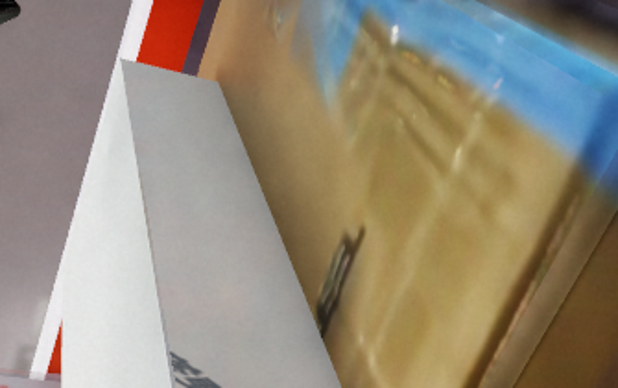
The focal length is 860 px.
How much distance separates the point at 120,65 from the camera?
0.517 meters

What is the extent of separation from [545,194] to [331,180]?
0.460 feet

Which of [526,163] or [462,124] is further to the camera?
[462,124]

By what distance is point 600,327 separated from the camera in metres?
0.222

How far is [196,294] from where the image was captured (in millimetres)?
326

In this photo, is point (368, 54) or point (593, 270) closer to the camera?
point (593, 270)

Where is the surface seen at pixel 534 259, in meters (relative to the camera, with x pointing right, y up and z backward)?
(0.057, -0.017, -0.219)

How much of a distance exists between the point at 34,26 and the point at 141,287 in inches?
16.85

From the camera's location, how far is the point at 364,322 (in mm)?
299

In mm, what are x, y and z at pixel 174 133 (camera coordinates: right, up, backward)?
(-70, 31, -452)

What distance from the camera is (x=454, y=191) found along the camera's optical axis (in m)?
0.260

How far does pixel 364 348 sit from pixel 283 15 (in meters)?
0.215

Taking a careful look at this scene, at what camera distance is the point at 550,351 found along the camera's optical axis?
22.2cm

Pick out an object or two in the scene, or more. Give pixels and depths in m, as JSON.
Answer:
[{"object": "white box", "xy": [205, 339], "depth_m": 0.304}]

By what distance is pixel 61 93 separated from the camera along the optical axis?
0.736 m

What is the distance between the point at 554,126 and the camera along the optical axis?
22.1 cm
